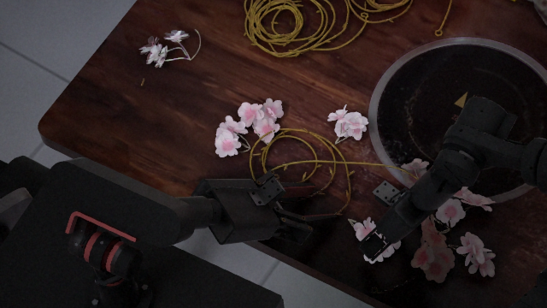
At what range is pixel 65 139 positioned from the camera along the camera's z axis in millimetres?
2342

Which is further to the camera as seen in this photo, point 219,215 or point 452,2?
point 452,2

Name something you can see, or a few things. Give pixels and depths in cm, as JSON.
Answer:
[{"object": "pink blossom sprigs", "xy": [348, 122], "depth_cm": 228.1}, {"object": "large yellow wire coil", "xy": [253, 8], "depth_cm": 244.2}, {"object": "loose pink blossom sprig", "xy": [174, 36], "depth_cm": 239.7}]

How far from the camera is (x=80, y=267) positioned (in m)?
1.619

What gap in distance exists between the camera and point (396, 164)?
228.1cm

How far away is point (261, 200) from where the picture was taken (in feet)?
6.952

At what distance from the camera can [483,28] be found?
2404 millimetres

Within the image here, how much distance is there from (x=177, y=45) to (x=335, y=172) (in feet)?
1.178

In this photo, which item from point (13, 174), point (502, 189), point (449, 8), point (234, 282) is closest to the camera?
point (234, 282)

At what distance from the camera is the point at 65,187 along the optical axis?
4.871ft

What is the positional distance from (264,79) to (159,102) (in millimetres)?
174

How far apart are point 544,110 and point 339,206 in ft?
1.203

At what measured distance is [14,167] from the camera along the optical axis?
6.716 feet

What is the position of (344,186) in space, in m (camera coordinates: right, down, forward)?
(0.111, 0.050, 2.268)

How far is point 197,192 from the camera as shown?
6.896 feet

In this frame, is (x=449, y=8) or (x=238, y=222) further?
(x=449, y=8)

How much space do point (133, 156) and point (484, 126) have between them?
0.684 metres

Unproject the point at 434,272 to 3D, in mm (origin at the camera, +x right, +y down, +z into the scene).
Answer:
(239, 176, 2170)
